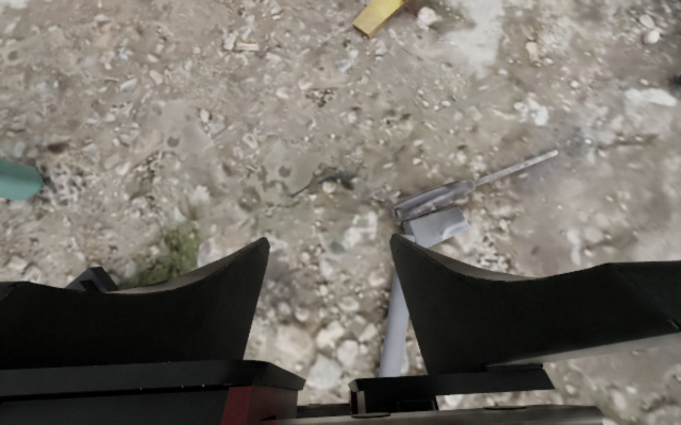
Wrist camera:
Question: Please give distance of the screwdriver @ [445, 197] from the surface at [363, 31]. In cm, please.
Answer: The distance is about 28.3 cm.

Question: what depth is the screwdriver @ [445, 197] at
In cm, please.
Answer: 26.1 cm from the camera.

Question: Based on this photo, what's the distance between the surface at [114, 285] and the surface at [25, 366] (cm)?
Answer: Close to 28.0 cm.

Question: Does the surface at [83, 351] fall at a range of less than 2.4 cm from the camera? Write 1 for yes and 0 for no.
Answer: 0

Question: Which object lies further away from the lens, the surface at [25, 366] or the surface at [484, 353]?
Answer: The surface at [484, 353] is farther.

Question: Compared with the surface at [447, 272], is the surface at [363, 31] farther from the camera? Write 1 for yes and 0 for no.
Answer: 1

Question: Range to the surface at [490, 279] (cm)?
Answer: It's about 6.2 cm away.

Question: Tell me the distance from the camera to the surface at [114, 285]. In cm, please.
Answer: Maybe 22.7 cm.

